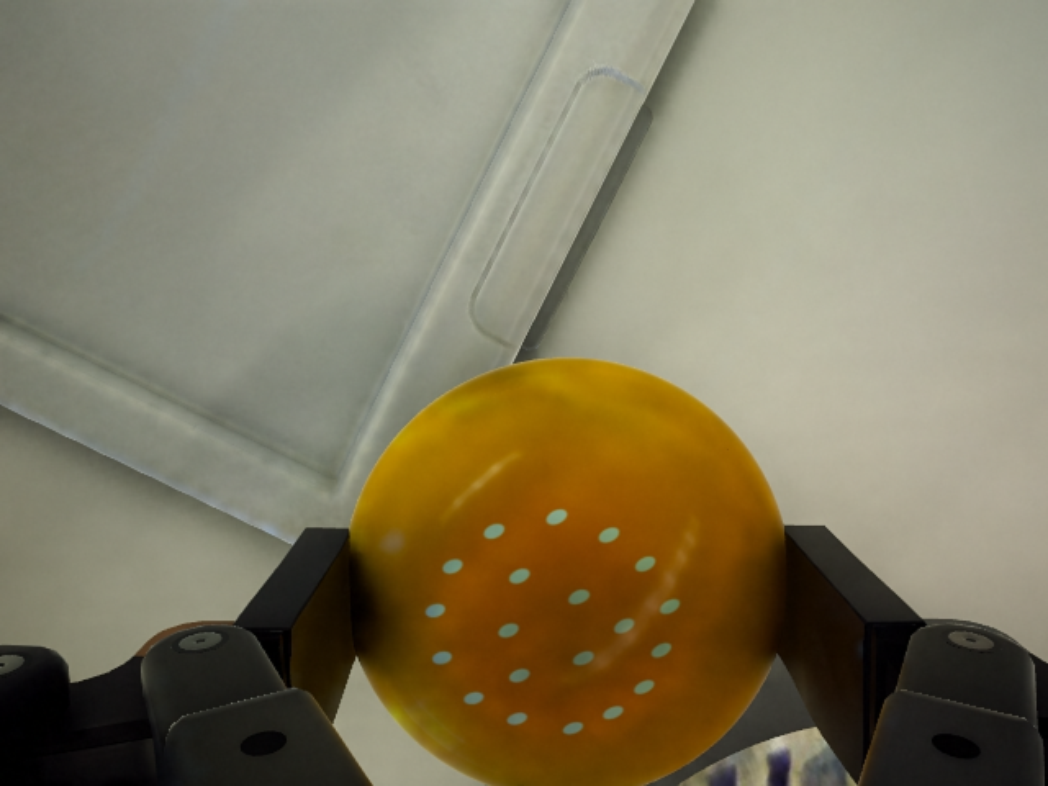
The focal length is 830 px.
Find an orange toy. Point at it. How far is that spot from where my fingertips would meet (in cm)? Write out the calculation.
Where the fingertips would meet: pixel (564, 575), depth ≈ 14.3 cm
Orange toy: pixel (608, 587), depth ≈ 11.9 cm
Forward = object depth − fingertip depth = 11.9 − 14.3 = -2.4 cm
Right of the fingertips ≈ 0.5 cm
Down from the fingertips ≈ -0.4 cm
Straight-line distance = √(forward² + right² + down²) = √((-2.4)² + 0.5² + (-0.4)²) = 2.5 cm
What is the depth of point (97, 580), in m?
0.21
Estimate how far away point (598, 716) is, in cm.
12.2
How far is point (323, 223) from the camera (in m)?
0.19
